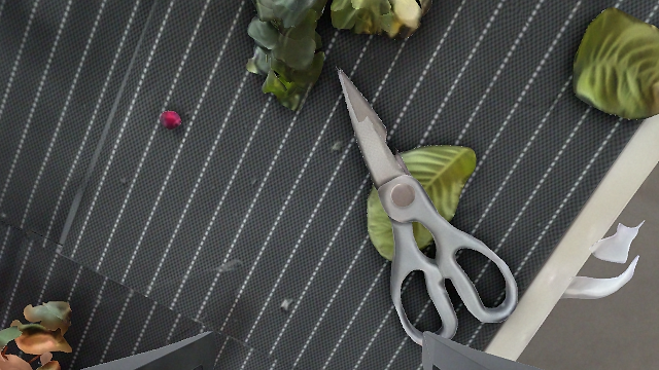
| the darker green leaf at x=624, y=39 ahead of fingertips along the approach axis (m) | 0.079 |
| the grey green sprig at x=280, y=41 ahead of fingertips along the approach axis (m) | 0.077 |
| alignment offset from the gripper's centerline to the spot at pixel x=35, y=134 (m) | left by 0.197, then up by 0.090 |
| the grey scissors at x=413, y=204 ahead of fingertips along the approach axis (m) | 0.075 |
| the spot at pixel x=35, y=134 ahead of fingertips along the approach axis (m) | 0.106 |
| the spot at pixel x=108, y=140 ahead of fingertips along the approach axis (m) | 0.102 |
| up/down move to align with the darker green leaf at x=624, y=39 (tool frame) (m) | up by 0.145 |
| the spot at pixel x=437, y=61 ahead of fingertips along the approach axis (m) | 0.089 |
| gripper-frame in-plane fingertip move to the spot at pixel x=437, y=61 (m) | right by 0.072, then up by 0.135 |
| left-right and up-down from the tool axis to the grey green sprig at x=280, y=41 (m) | left by 0.024, then up by 0.143 |
